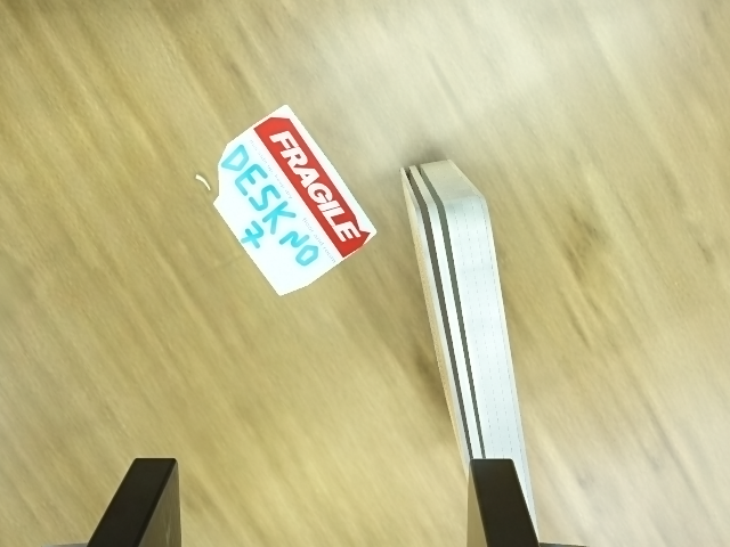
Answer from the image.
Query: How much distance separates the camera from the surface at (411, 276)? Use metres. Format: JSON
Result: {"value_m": 0.337}
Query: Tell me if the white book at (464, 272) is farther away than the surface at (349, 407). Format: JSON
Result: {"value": false}
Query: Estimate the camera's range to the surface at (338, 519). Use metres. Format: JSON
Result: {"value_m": 0.353}
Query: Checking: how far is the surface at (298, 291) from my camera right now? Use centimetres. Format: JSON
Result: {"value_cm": 33.7}
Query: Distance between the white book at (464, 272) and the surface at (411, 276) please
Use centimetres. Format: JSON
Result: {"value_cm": 10.3}
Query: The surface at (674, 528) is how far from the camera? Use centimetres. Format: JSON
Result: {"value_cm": 35.5}
